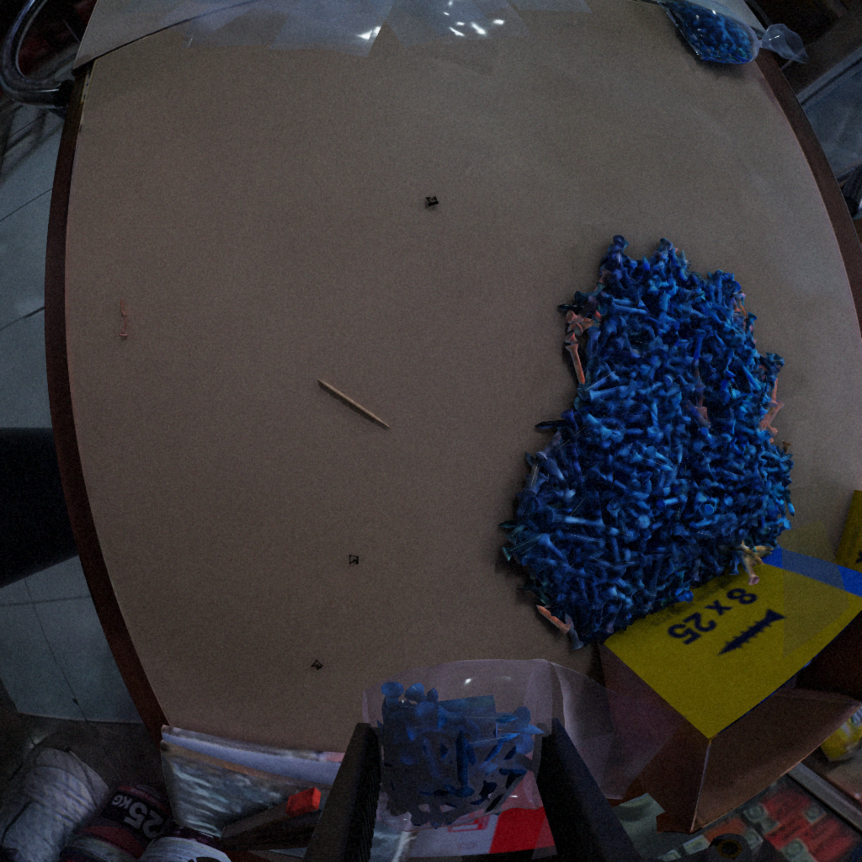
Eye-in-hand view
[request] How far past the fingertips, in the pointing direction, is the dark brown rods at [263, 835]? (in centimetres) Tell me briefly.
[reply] 5.9 cm more.
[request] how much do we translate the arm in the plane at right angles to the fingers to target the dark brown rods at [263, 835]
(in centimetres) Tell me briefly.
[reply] Slide 11.2 cm to the left and 14.5 cm down.
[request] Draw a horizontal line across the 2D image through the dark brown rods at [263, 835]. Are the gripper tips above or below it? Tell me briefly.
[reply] In the 2D image, the gripper tips are above the dark brown rods at [263, 835].
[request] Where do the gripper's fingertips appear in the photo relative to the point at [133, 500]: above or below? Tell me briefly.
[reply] The gripper's fingertips appear below the point at [133, 500] in the photo.
